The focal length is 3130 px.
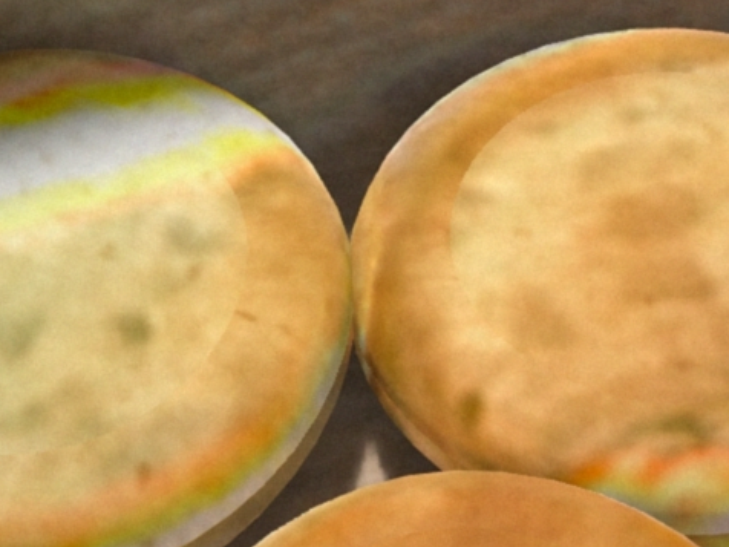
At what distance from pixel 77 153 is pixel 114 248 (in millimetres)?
20

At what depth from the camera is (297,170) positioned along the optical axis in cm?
48.4

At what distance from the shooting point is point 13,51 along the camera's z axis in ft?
1.641

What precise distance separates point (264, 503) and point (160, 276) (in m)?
0.038

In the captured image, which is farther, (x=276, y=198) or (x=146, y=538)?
(x=276, y=198)

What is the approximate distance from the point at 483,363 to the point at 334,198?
0.065 metres

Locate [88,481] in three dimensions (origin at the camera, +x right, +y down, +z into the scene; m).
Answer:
(-0.039, 0.030, 0.445)

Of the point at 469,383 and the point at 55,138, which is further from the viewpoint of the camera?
the point at 55,138

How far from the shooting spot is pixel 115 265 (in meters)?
0.470

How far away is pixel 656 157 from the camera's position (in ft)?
1.588

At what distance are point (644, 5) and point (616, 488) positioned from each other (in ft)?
0.404

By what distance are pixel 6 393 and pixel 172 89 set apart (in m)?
0.063

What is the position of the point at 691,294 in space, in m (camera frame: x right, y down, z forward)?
(0.048, 0.003, 0.463)

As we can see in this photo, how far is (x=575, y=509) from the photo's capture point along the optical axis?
42.8 centimetres

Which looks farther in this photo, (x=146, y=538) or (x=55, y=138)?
(x=55, y=138)

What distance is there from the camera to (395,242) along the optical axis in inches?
18.77

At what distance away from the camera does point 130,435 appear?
0.450 meters

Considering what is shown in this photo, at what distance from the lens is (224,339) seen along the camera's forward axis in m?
0.461

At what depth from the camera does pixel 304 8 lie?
536mm

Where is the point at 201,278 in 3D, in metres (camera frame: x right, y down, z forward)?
(-0.024, 0.001, 0.468)

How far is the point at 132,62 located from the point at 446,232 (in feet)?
0.198
